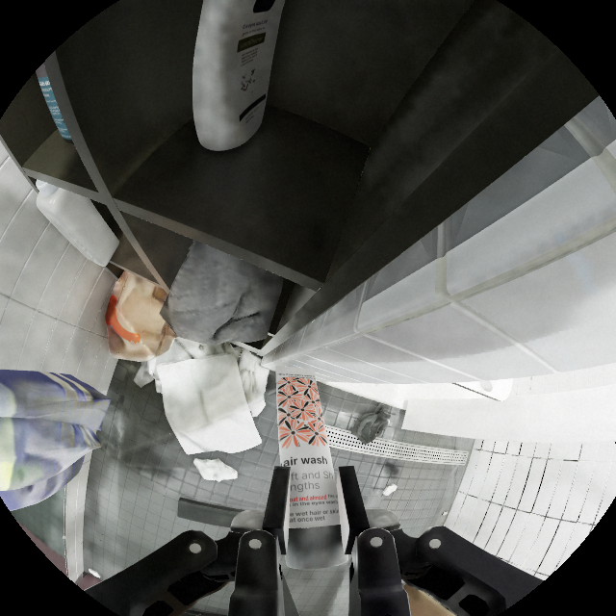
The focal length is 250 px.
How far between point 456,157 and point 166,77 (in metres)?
0.224

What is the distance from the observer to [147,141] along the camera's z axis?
0.152 m

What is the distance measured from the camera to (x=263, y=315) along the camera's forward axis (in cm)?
34.1

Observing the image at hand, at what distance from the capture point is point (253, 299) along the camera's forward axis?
30.0cm

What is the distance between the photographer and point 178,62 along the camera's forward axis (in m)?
0.114

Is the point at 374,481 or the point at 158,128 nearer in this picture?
the point at 158,128

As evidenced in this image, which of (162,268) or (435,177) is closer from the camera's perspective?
(435,177)

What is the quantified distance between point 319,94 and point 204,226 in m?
0.195

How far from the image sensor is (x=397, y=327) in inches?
4.97

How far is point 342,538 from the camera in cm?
6.9

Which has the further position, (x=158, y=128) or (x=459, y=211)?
(x=158, y=128)

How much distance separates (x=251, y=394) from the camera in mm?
710

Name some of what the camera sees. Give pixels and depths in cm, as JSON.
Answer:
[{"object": "paper towel", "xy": [206, 422], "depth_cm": 62.7}]

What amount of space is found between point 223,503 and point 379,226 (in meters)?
0.906

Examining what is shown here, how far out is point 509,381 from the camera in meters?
0.428

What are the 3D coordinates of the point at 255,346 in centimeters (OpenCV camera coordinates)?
(-13.8, 10.0, 64.2)

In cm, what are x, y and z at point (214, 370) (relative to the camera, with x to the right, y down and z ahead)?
(-27.3, 18.1, 67.5)

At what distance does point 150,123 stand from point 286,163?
13.2 centimetres
